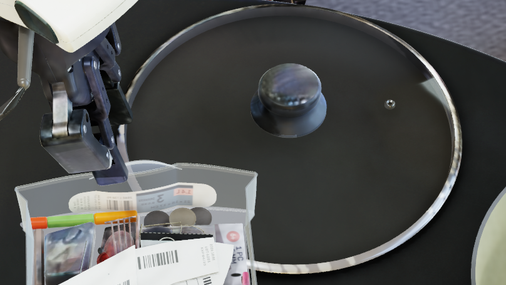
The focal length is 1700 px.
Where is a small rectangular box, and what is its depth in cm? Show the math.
Position in the image: (75, 252)
Opposite edges: (44, 253), (93, 253)
Size in pixels = 93 − 44 = 49 px
True size ≈ 3.3 cm
Depth = focal length × true size / size in pixels = 1700 × 3.3 / 49 = 114.5 cm
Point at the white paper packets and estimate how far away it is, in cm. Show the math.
Position in the image: (198, 262)
Opposite edges: (136, 274), (216, 257)
Size in pixels = √((216 − 136)² + (274 − 257)²) = 82 px
True size ≈ 5.5 cm
Depth = focal length × true size / size in pixels = 1700 × 5.5 / 82 = 114.0 cm
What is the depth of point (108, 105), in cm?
107.4
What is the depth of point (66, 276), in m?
1.132
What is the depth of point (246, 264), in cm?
114.2
